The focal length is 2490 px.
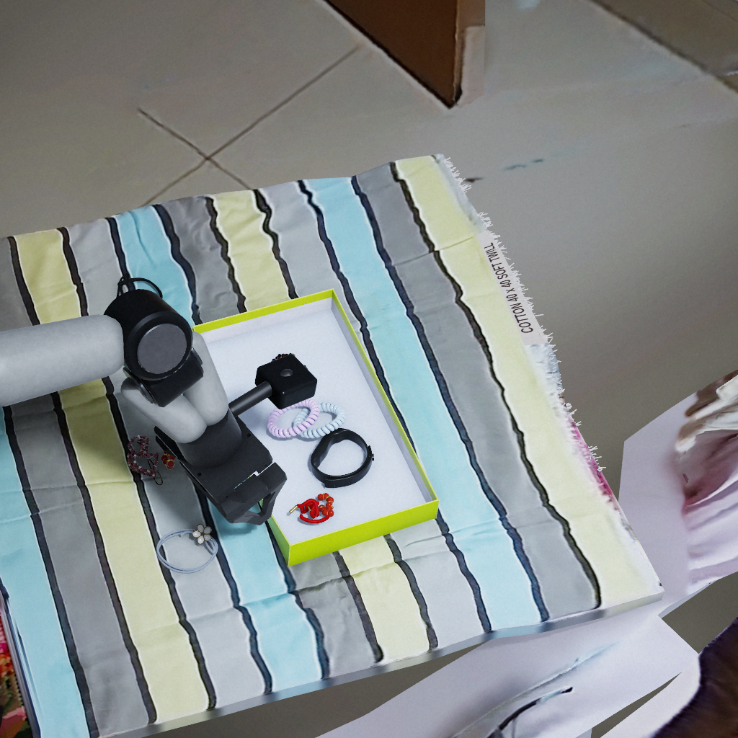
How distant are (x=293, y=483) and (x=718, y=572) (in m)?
0.41

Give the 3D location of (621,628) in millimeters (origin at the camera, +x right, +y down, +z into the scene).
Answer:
(237, 243, 2332)

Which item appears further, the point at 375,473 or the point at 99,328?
the point at 375,473

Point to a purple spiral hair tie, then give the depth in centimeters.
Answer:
(270, 421), 243.0 centimeters

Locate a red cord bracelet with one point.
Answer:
(314, 513)

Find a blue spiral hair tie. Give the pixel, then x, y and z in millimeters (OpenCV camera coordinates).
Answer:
(337, 411), at (-31, 41, 2427)

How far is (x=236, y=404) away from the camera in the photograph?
2234mm

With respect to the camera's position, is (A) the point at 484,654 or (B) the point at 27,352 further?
(A) the point at 484,654

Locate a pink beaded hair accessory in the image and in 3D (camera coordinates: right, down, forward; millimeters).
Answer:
[129,456], at (-232, 85, 2414)

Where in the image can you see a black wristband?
(340, 482)

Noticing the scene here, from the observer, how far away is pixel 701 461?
246.6 centimetres

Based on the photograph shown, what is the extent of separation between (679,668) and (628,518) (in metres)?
0.19

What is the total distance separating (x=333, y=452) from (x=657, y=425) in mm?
352

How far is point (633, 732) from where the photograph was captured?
89.39 inches

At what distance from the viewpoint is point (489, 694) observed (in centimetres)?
232.1

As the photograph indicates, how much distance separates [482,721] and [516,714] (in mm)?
33

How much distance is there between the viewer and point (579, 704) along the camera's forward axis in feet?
7.52

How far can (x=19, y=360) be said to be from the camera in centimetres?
204.7

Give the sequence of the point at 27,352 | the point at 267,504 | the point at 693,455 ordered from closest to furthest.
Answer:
the point at 27,352 < the point at 267,504 < the point at 693,455

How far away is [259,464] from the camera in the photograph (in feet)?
7.30

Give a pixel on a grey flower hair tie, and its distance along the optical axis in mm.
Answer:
(202, 535), 2348 mm

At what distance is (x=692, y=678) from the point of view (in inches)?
90.76

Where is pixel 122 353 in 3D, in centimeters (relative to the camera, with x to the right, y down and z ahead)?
(-20.8, -1.3, 209.6)
